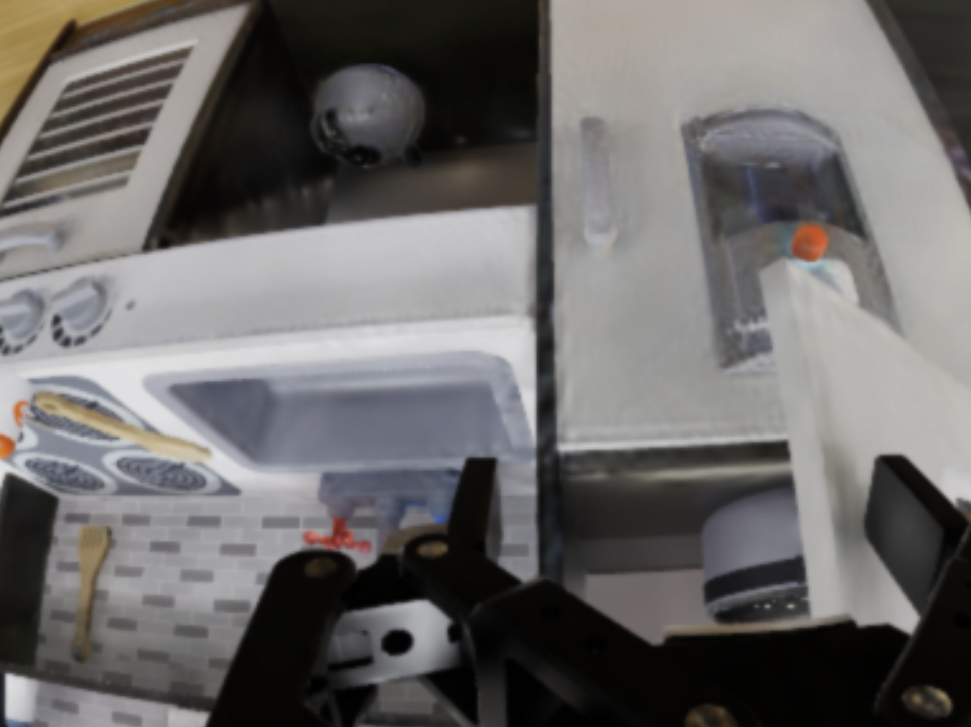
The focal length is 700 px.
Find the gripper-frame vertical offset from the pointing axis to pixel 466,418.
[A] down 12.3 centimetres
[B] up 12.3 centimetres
A
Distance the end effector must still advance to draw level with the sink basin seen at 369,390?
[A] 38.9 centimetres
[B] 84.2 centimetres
A
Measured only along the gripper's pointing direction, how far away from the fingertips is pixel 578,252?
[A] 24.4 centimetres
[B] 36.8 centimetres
A
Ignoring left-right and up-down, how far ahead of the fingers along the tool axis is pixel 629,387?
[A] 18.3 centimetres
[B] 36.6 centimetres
A
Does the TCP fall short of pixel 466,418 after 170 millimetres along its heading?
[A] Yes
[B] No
A
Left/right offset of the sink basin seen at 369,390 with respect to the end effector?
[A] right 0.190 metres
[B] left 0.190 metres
B
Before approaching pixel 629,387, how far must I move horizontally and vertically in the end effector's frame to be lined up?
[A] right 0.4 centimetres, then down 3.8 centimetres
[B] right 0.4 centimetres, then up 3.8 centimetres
A
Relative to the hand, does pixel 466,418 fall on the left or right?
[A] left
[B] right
A
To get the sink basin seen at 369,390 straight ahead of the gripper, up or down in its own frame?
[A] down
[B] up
A
